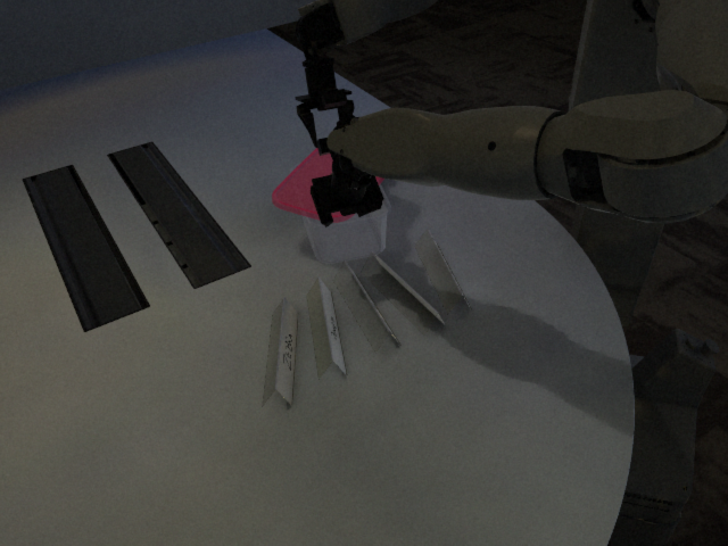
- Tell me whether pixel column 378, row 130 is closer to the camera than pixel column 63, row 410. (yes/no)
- Yes.
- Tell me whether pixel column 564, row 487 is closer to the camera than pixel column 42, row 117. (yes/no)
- Yes.
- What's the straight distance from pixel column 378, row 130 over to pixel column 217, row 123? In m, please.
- It's about 0.97 meters.
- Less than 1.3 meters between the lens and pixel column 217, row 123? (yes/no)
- No.
